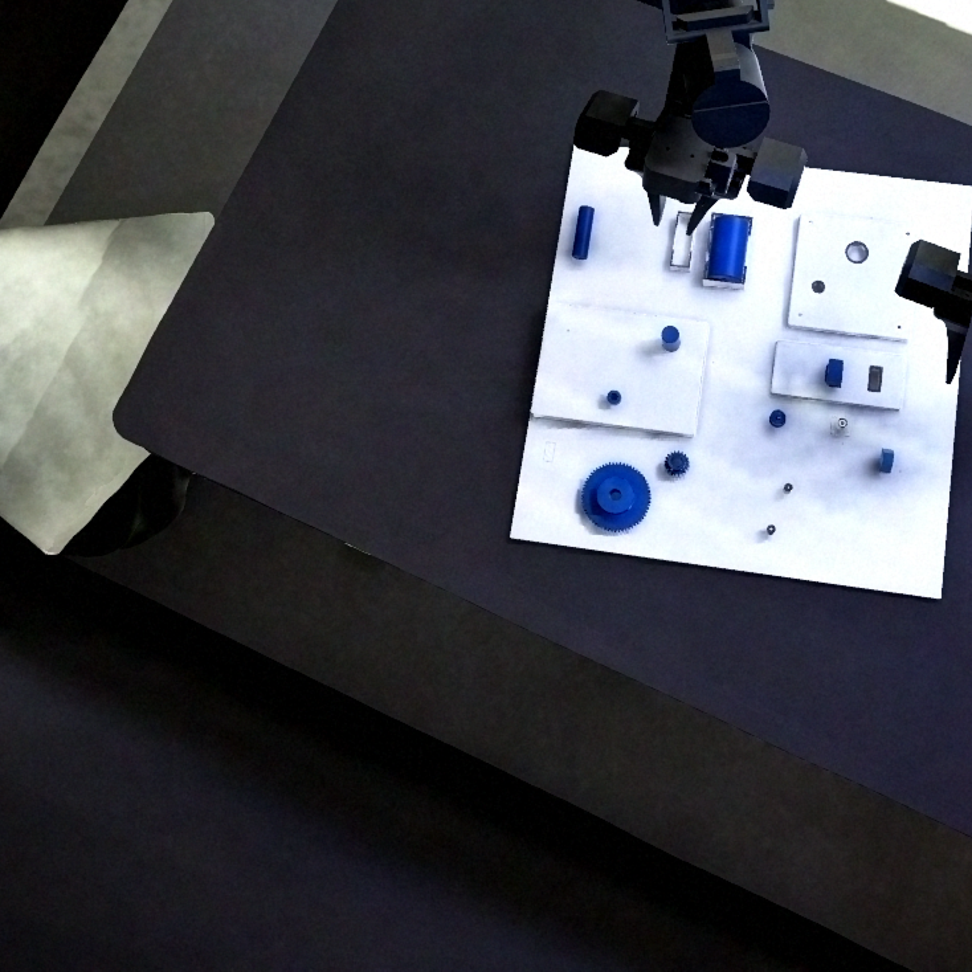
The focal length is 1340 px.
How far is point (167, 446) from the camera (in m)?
1.249
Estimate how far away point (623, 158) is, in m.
1.289
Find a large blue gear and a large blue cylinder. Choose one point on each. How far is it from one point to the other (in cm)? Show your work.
Large blue gear: at (597, 494), depth ≈ 118.6 cm
Large blue cylinder: at (727, 254), depth ≈ 122.2 cm
Offset across the image ≈ 24.4 cm
Depth offset = 122.2 − 118.6 = 3.6 cm
Straight-line distance = √(offset across the image² + depth offset²) = √(24.4² + 3.6²) = 24.7 cm
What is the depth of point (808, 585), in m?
1.180
